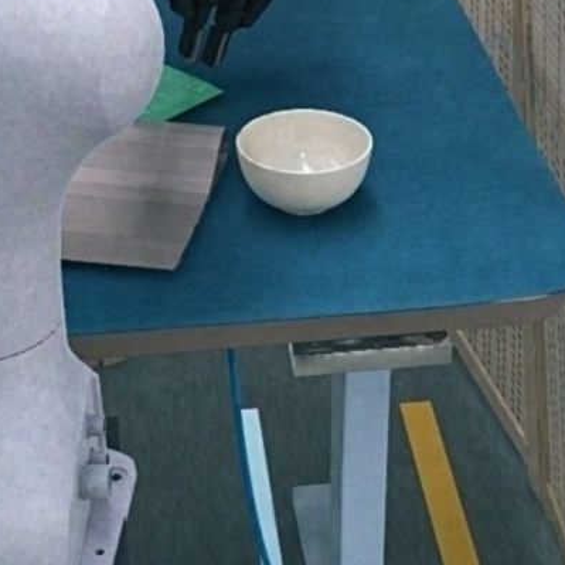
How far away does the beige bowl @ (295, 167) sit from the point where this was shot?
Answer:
1.53 meters
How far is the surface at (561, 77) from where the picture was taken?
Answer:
1.81 meters
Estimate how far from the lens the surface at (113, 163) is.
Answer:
1.53 meters
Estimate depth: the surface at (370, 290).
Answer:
1.38 meters
